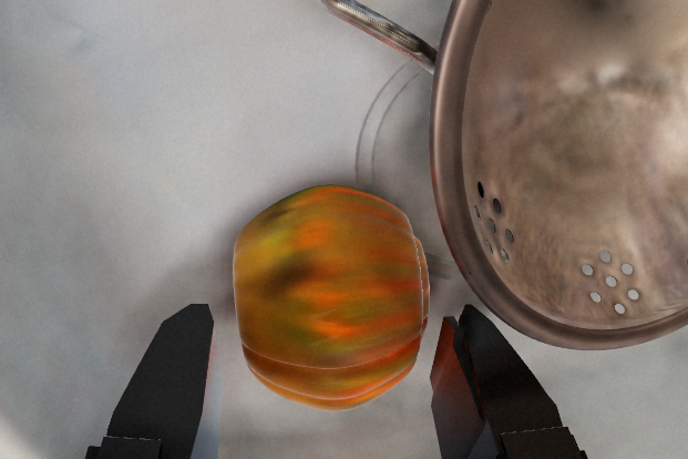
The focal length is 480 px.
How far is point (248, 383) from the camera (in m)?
0.151
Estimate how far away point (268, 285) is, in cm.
10.2
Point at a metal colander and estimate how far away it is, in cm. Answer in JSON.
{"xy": [557, 70], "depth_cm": 8.2}
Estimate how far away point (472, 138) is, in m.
0.080
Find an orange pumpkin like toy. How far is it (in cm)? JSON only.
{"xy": [368, 284], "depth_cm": 9.7}
